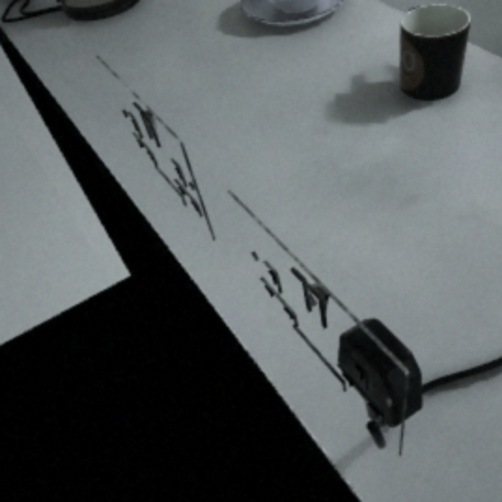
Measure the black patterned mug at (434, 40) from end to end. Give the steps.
True size: about 12.8 cm
Edge pixels: (434, 3), (434, 100)
Size in the image = 100 - 3 = 97 px
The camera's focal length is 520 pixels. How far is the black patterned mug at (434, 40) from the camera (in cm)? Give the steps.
Depth = focal length * true size / size in the image = 520 * 12.8 / 97 = 68.6 cm
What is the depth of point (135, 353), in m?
1.65
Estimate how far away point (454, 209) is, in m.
0.60
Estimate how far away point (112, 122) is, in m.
0.80
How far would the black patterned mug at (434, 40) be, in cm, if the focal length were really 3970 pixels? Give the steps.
Depth = focal length * true size / size in the image = 3970 * 12.8 / 97 = 523.9 cm
